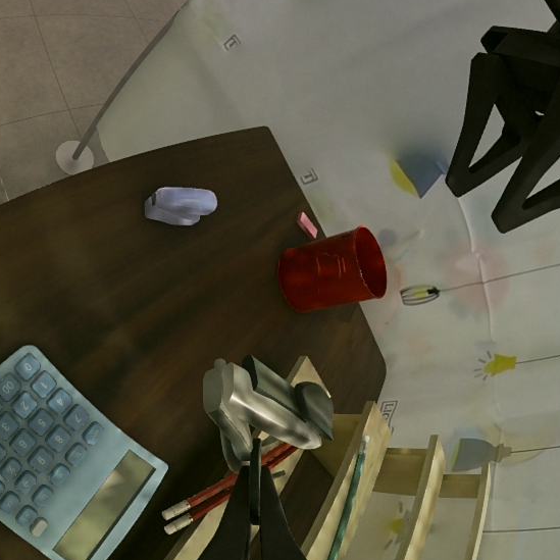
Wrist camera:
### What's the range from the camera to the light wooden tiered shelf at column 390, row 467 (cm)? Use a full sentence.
The distance from the camera to the light wooden tiered shelf at column 390, row 467 is 35 cm.

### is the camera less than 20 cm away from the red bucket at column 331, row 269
No.

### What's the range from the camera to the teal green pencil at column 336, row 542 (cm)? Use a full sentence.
From the viewpoint of this photo, the teal green pencil at column 336, row 542 is 23 cm away.

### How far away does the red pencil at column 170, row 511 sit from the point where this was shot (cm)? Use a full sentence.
The red pencil at column 170, row 511 is at a depth of 18 cm.

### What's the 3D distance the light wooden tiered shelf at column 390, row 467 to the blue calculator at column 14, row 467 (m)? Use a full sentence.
A string stretched from the light wooden tiered shelf at column 390, row 467 to the blue calculator at column 14, row 467 would measure 0.40 m.

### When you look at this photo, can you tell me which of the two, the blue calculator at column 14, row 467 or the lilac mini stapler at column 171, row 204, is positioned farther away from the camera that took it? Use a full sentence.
Of the blue calculator at column 14, row 467 and the lilac mini stapler at column 171, row 204, the one with the larger depth is the lilac mini stapler.

